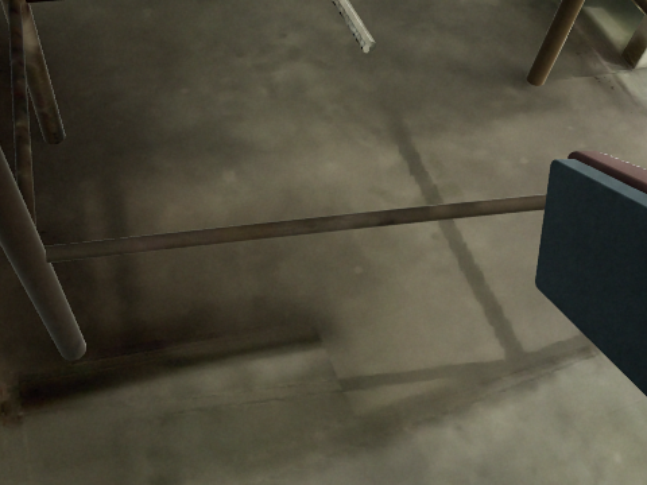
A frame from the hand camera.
From where the picture was taken, the thin pale rod located at [353, 26] is about 21.0 centimeters away.
In the comparison between point [626, 295] and point [27, 259], the closer to the camera is point [626, 295].
The depth of point [646, 28] is 106.8 centimeters.
In camera coordinates, point [33, 263] has a depth of 51.6 centimeters.
A string stretched from the thin pale rod located at [353, 26] to point [19, 117] would measure 49.7 centimeters.
The camera sees point [19, 117] at a depth of 61.3 centimeters.
In camera coordinates, point [19, 104] has a depth of 62.3 centimeters.
Point [19, 104] and point [27, 259] are 19.2 centimeters apart.
